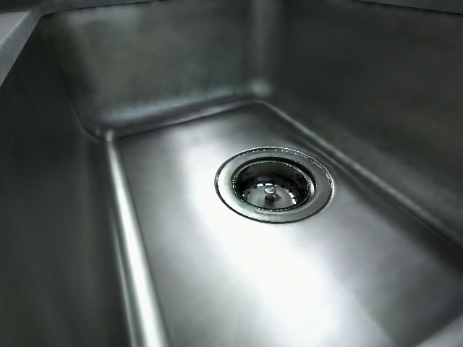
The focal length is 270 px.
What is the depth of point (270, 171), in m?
0.318
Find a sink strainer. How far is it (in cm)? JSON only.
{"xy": [256, 182], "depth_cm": 31.7}
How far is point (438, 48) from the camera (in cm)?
20.5
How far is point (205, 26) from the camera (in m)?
0.354
